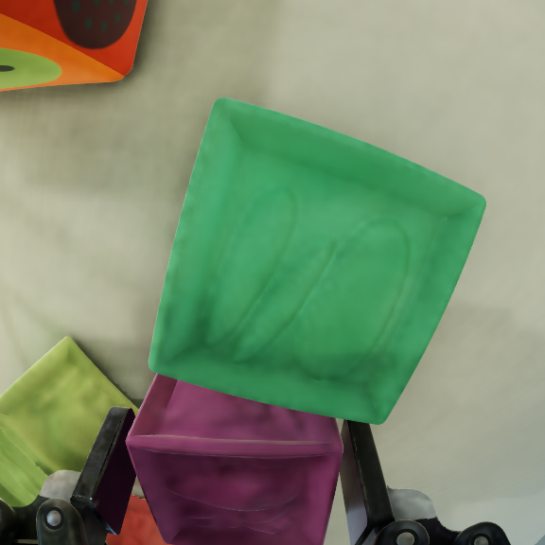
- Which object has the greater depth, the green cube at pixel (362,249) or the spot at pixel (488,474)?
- The spot at pixel (488,474)
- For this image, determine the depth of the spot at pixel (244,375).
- 2.6 inches
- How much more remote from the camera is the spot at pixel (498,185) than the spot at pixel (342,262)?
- 1.8 inches
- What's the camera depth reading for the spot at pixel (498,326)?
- 4.9 inches
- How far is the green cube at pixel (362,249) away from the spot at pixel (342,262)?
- 0.2 inches
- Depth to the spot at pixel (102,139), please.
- 4.0 inches
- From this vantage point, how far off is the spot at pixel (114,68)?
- 3.4 inches
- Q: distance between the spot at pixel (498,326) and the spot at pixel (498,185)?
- 2.4 inches
